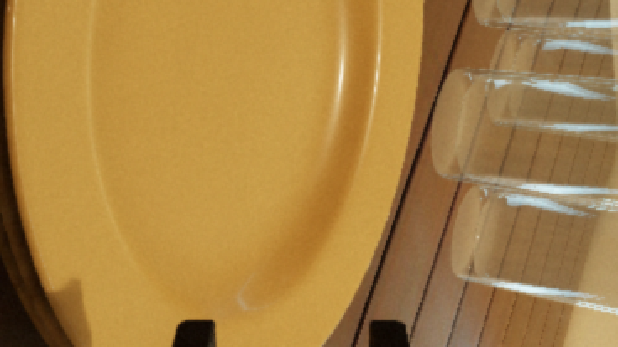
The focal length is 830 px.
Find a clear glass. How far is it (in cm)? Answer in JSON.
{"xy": [494, 126], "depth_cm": 46.8}
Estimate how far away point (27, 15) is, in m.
0.169
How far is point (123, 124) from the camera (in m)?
0.229
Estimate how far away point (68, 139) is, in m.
0.191
